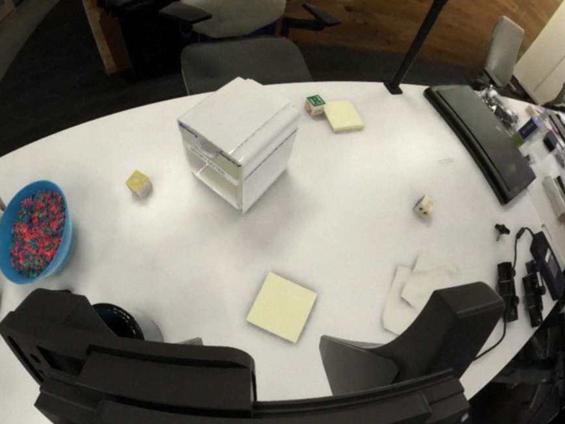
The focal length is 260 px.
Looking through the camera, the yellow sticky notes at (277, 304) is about 34.9 cm away.
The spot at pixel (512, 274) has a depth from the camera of 39.7 cm.
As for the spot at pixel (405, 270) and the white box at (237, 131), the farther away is the spot at pixel (405, 270).
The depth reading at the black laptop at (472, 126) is 58.1 cm.
